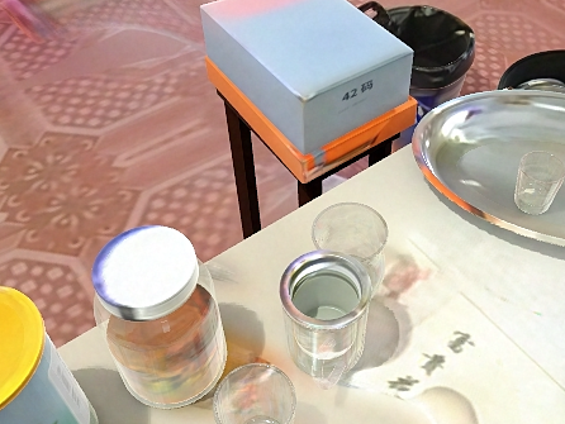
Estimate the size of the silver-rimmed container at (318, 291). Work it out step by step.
Physical span ~ 7.4 cm
Opposite edges: (279, 289), (370, 289)
Apparent span = 370 - 279 = 91 px
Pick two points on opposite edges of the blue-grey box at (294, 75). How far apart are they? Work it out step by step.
Physical span ~ 19.9 cm
Opposite edges: (245, 120), (363, 14)
Apparent span = sqrt((363 - 245)**2 + (120 - 14)**2) = 159 px
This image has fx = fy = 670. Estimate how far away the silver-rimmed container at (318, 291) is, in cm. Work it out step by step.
Distance from the camera = focal length * physical span / apparent span = 670 * 7.4 / 91 = 54.5 cm
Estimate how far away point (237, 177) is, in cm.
103.8
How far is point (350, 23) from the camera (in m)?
0.813
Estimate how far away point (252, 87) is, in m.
0.801
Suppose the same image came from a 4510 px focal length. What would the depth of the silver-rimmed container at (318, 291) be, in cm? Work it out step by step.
Distance from the camera = focal length * physical span / apparent span = 4510 * 7.4 / 91 = 366.7 cm
